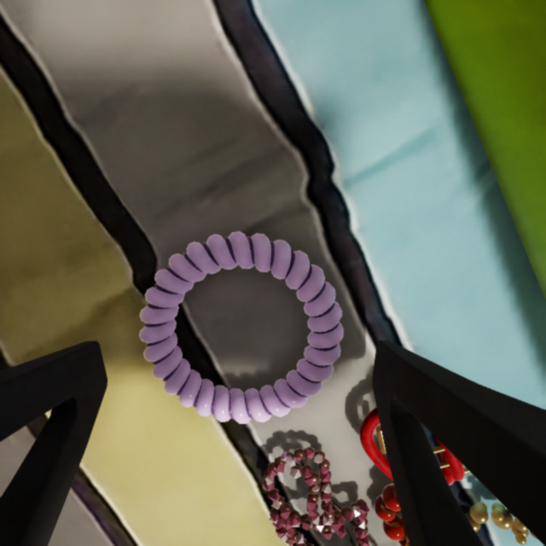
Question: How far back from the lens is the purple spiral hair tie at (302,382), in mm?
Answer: ~100 mm.

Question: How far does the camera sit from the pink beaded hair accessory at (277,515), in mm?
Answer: ~114 mm.

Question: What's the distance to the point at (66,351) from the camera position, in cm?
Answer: ~8.2 cm.

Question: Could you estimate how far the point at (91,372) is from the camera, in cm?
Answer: ~9.1 cm.

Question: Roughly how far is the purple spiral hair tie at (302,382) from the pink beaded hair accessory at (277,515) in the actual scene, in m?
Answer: ~0.048 m.

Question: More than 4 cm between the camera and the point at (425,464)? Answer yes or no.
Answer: Yes.

